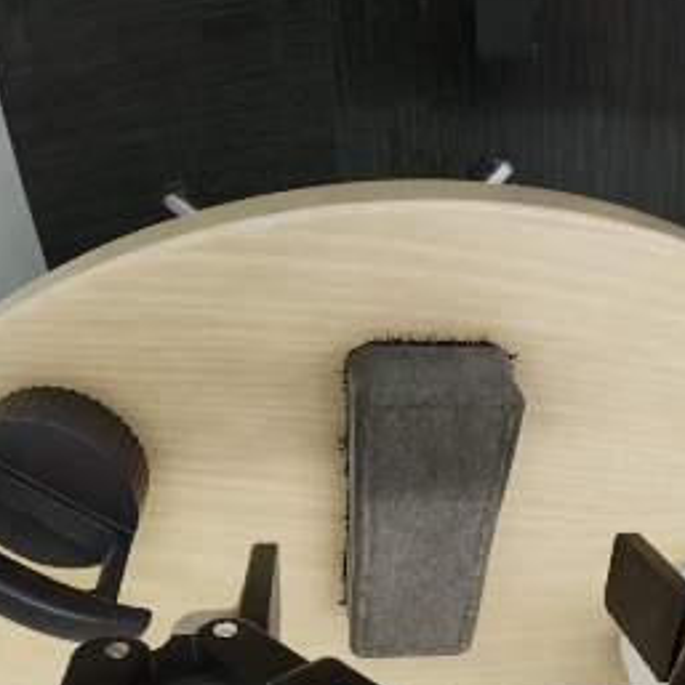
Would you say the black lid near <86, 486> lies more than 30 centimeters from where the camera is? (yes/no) No
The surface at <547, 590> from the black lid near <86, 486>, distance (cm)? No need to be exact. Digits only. 19
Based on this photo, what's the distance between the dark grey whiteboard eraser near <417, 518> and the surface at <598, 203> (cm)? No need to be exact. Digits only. 12
